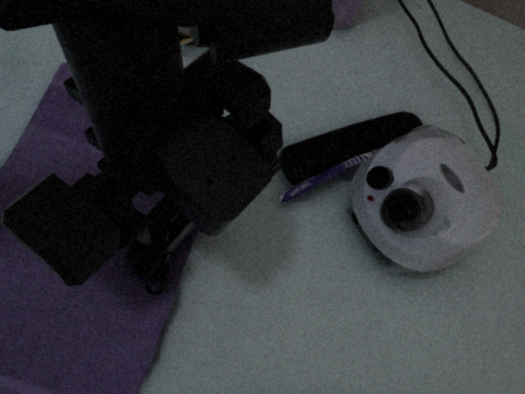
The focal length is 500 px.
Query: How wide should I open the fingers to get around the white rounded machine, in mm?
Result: 139 millimetres
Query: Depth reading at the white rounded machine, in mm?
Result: 462 millimetres
